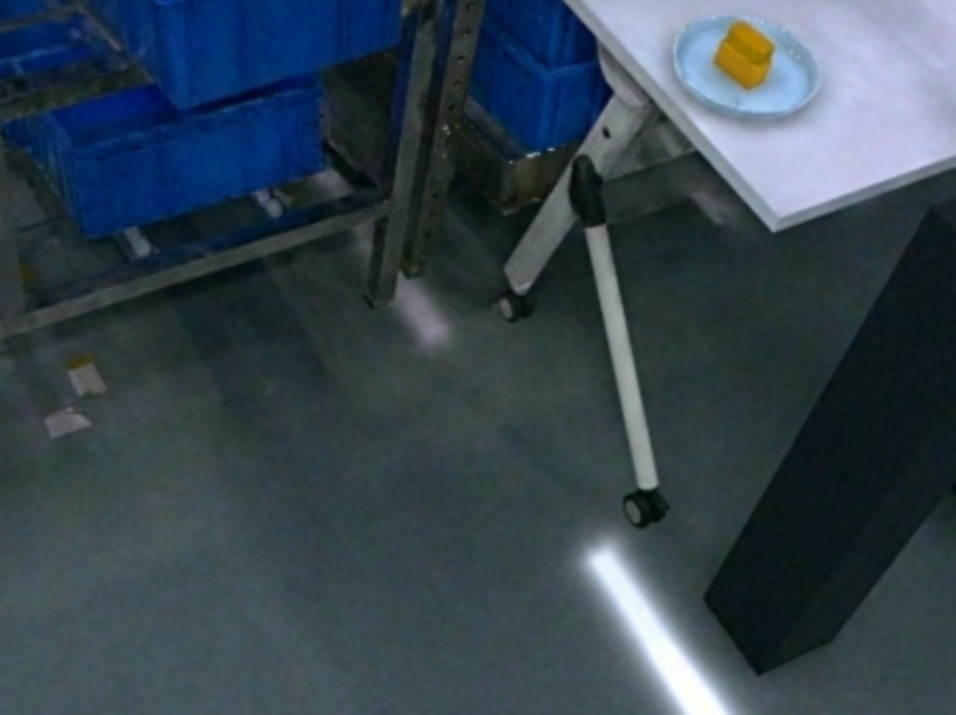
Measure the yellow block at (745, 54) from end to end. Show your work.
Real span ≈ 6.6 cm
Opposite edges: (724, 39), (767, 71)
Span in the image = √((767 - 724)² + (71 - 39)²) = 54 px
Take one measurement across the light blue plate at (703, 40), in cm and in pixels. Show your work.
Real span ≈ 18.1 cm
Opposite edges: (675, 67), (820, 67)
Span in the image = 820 - 675 = 145 px
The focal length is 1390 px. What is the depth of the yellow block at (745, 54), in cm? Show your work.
Depth = focal length · real span / span in the image = 1390 · 6.6 / 54 = 169.9 cm
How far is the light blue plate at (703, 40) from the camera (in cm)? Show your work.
Depth = focal length · real span / span in the image = 1390 · 18.1 / 145 = 173.5 cm
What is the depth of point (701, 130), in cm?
168.5
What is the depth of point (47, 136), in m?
2.21
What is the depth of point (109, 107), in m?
2.40
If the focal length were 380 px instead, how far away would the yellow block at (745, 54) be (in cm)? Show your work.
Depth = focal length · real span / span in the image = 380 · 6.6 / 54 = 46.4 cm
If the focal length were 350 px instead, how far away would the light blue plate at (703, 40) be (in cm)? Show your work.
Depth = focal length · real span / span in the image = 350 · 18.1 / 145 = 43.7 cm
